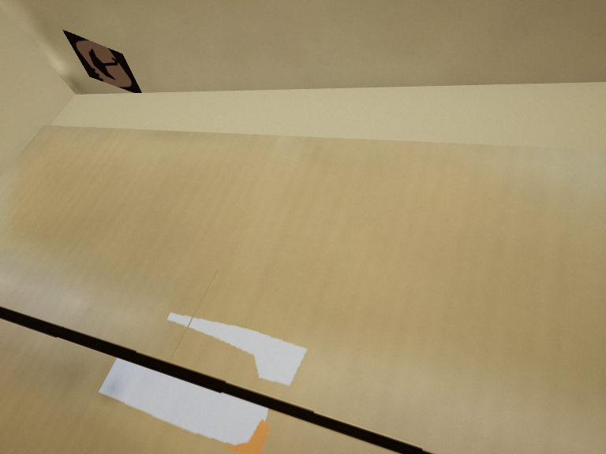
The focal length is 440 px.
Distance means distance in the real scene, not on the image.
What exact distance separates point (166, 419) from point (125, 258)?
0.308ft

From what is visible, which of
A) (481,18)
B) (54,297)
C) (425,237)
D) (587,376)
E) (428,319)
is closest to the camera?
(587,376)

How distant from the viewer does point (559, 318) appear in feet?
0.516

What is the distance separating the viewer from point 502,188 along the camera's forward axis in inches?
7.63

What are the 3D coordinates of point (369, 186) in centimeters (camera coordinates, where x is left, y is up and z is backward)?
(-3.3, 2.0, -21.6)

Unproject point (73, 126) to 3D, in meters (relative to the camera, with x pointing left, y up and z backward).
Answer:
(0.173, 0.076, -0.330)

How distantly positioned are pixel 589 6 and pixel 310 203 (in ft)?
0.498

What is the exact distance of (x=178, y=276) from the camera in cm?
21.9

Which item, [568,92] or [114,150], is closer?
[568,92]

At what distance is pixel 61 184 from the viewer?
0.292 meters

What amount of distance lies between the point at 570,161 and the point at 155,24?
25.0 centimetres

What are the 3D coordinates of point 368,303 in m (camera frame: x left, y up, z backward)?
(-0.027, -0.032, -0.182)

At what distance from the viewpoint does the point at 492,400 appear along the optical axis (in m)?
0.149

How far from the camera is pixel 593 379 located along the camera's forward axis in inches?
5.67

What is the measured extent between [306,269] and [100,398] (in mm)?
107

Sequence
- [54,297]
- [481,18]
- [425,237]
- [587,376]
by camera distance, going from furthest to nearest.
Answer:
[54,297] → [481,18] → [425,237] → [587,376]

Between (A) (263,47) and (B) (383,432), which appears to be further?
(A) (263,47)

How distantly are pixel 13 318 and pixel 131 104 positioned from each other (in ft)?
0.584

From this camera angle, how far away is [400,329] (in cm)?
17.2

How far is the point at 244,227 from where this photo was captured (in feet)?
0.737

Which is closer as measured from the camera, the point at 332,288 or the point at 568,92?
the point at 332,288

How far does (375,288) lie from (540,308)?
6.2 centimetres

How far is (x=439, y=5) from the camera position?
21.4 centimetres
